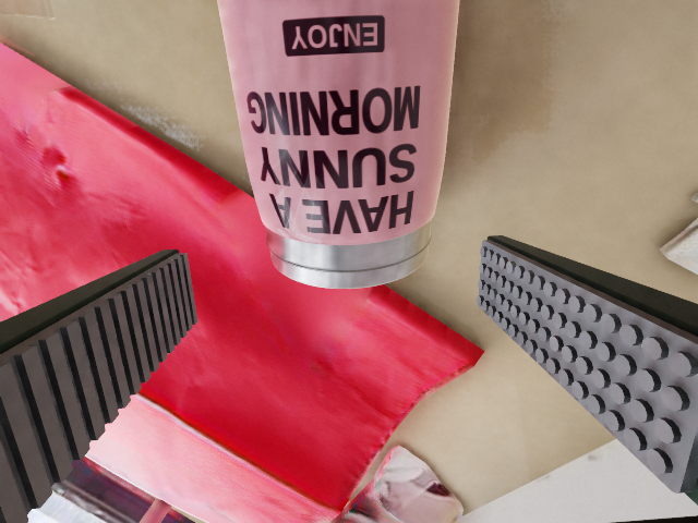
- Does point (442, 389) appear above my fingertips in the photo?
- No.
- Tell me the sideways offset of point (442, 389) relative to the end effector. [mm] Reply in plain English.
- I need to move sideways to line up with point (442, 389), and the move is 79 millimetres to the right.
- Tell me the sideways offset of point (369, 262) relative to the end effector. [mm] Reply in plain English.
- I need to move sideways to line up with point (369, 262), and the move is 13 millimetres to the right.
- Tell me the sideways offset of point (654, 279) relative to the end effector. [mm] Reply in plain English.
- I need to move sideways to line up with point (654, 279), and the move is 165 millimetres to the right.
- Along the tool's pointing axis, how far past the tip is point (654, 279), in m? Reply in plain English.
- Looking down the gripper's axis, the fingertips are behind point (654, 279) by 0.048 metres.
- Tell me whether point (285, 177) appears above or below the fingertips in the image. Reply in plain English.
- In the image, point (285, 177) is above the fingertips.
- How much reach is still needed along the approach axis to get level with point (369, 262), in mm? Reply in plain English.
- Counting only the direction the gripper points, point (369, 262) is ahead of the jaw tips by 14 millimetres.
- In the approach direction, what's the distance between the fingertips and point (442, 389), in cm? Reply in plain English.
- For the fingertips to be even with point (442, 389), the arm must advance 10.7 centimetres.
